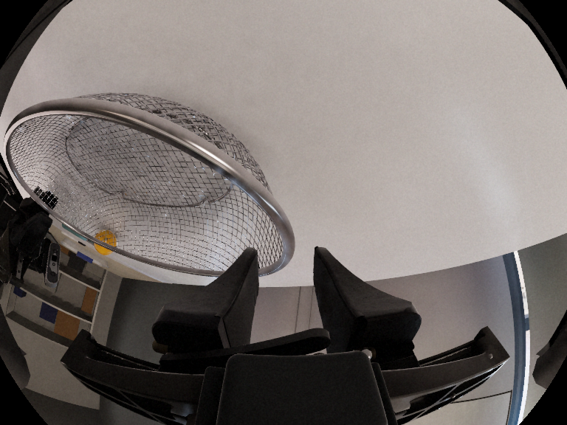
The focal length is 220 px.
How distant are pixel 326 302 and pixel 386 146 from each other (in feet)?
0.34

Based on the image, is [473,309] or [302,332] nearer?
[302,332]

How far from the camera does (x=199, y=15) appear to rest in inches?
2.80

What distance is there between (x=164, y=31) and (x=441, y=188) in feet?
0.74

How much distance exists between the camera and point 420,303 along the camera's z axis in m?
0.63

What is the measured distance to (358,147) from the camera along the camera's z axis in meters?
0.14

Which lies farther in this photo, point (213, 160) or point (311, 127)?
point (311, 127)

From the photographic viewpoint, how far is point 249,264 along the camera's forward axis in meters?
0.10

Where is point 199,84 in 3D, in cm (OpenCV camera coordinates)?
(-5.0, -7.6, 10.8)

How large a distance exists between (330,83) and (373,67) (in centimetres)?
2.5

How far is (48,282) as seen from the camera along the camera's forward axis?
7.09 inches

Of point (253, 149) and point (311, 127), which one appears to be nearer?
point (311, 127)

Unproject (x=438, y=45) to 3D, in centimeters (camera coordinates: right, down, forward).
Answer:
(7.6, -8.2, 6.6)

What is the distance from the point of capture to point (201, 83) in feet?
0.35

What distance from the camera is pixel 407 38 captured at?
6.9 centimetres

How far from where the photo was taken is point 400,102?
0.330 ft

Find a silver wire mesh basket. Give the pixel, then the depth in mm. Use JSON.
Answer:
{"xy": [246, 180], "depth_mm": 74}

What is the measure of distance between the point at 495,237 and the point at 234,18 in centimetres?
36.8
